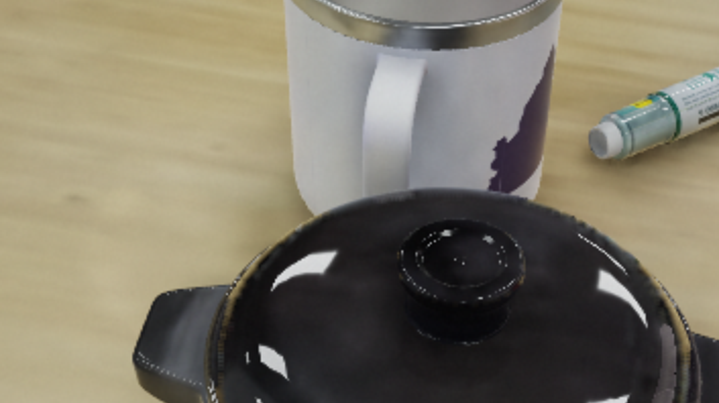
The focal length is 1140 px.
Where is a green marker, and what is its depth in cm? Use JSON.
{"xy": [713, 96], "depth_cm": 45.1}
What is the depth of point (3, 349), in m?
0.36
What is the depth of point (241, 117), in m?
0.45
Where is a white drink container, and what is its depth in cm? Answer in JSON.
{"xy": [467, 92], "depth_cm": 34.4}
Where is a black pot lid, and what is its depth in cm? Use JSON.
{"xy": [371, 344], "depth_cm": 26.7}
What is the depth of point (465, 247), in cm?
27.0
